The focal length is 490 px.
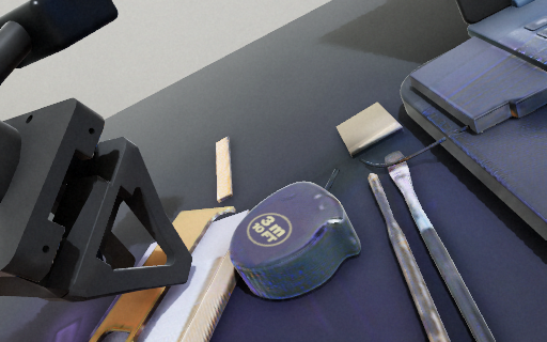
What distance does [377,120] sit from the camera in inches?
12.76

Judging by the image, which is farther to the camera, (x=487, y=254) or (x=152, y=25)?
(x=152, y=25)

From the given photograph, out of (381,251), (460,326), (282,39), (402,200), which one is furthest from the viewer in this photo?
(282,39)

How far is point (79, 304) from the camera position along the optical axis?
0.32m

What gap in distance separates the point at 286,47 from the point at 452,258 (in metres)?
0.38

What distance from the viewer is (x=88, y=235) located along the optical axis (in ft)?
0.59

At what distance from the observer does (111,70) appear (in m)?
1.21

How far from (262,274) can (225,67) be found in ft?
1.31

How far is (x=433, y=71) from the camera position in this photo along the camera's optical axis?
28.6 centimetres

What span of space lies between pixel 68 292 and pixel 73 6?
12.2 centimetres

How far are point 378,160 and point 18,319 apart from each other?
0.863ft

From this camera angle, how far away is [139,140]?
517 millimetres

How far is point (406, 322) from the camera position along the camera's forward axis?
19.7 cm

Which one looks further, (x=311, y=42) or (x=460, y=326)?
(x=311, y=42)

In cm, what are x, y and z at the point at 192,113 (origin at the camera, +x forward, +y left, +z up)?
(50.8, 8.3, 5.9)

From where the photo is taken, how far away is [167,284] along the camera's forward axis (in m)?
0.23

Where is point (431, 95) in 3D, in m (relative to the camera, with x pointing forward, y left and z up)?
(0.275, -0.088, 0.042)
